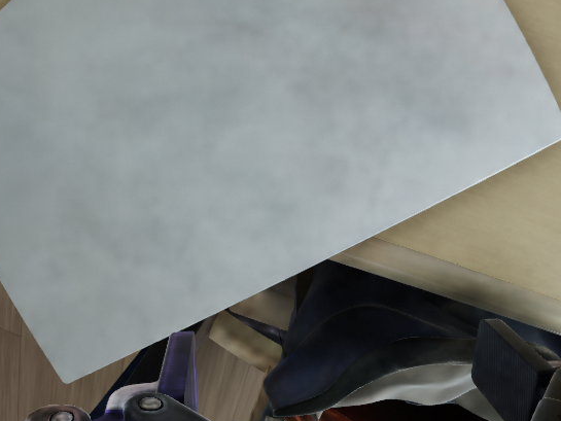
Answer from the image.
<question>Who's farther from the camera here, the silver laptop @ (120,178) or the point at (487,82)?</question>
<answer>the silver laptop @ (120,178)</answer>
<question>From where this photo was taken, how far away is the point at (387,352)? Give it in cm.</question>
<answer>28.3 cm</answer>
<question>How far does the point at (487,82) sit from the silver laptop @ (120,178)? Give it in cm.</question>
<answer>20.3 cm</answer>
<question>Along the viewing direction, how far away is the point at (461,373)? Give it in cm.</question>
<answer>28.9 cm</answer>
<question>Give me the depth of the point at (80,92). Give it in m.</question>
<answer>0.289 m</answer>
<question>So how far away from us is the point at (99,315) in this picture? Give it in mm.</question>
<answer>314 mm</answer>
